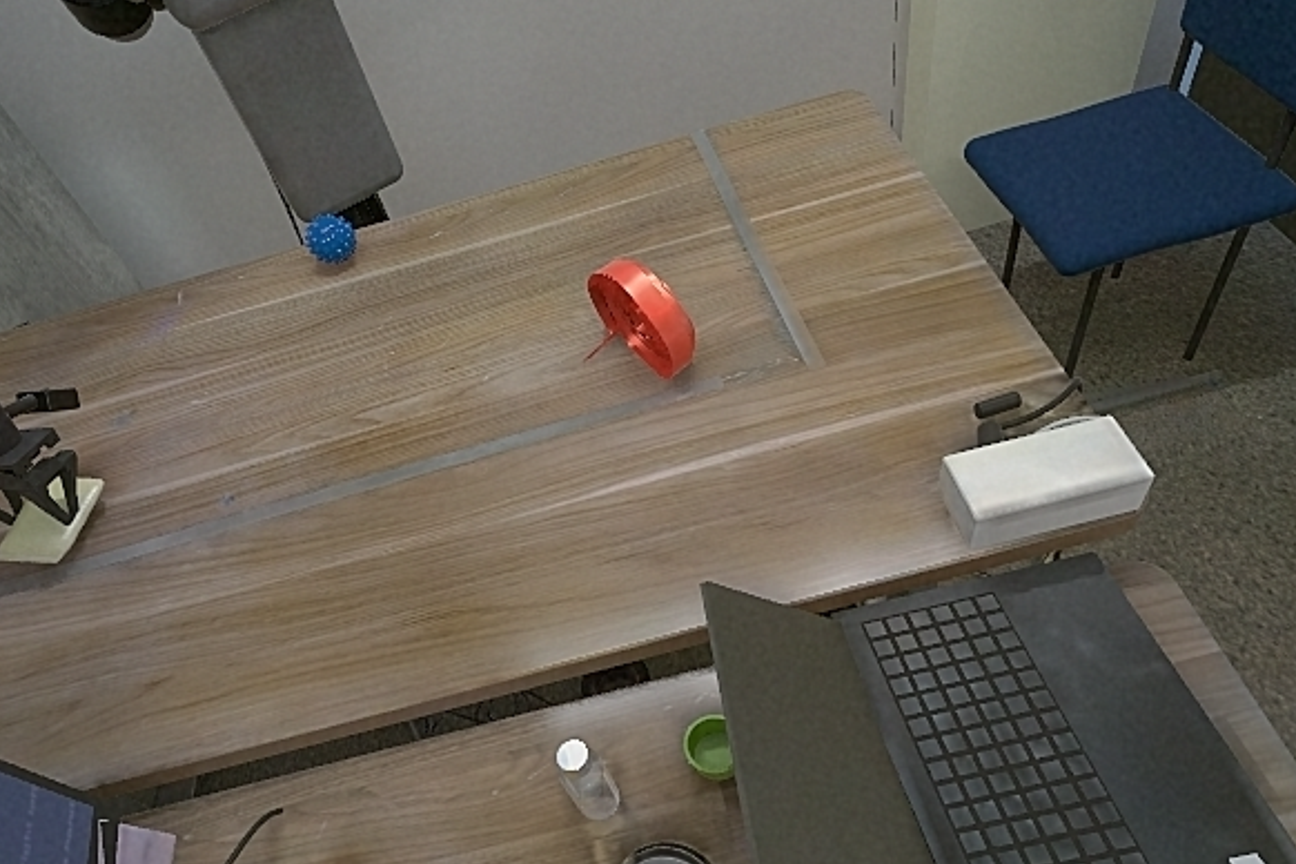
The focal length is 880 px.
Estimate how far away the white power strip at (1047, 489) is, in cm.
70.9
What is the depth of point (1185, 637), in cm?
68.7
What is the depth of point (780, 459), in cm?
82.1
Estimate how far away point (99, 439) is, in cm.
104.1
